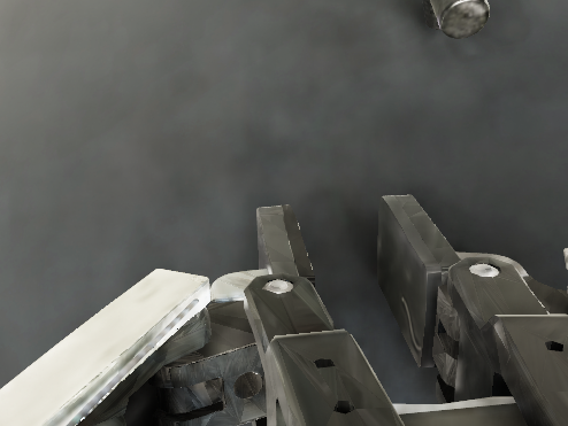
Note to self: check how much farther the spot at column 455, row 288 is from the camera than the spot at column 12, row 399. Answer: ~3.5 cm
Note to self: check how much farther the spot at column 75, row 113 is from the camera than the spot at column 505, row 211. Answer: ~7.2 cm
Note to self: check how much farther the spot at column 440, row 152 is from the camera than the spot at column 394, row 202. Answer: ~3.4 cm
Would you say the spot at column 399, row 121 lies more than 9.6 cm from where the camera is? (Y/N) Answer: Y
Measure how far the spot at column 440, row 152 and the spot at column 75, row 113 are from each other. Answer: ~12.4 cm
